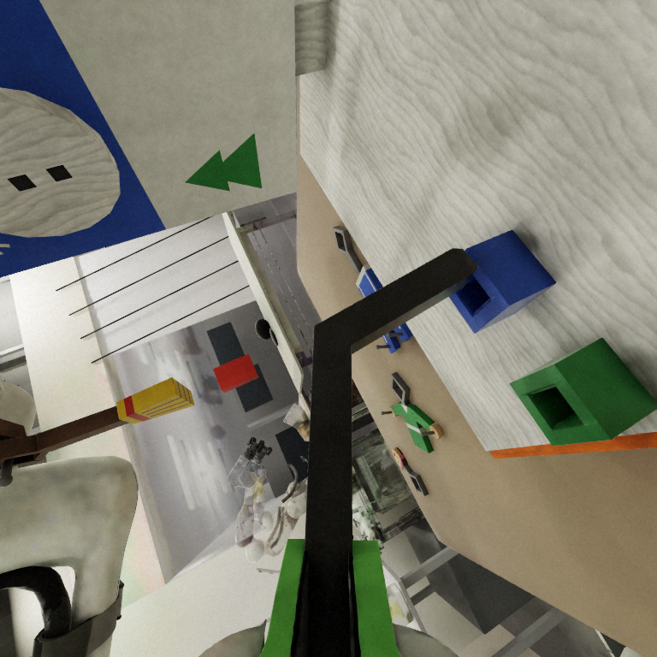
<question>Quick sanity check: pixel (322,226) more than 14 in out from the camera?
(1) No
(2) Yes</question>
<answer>2</answer>
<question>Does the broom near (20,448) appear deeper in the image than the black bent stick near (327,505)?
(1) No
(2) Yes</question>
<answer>2</answer>
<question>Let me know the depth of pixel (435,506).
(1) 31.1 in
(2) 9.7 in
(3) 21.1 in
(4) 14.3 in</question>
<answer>3</answer>
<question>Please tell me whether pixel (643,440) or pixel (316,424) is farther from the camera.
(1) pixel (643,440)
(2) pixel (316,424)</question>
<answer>1</answer>
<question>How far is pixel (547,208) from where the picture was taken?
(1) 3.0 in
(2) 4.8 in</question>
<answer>2</answer>
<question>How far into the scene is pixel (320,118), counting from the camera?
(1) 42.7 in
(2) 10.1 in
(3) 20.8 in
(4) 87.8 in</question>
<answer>2</answer>
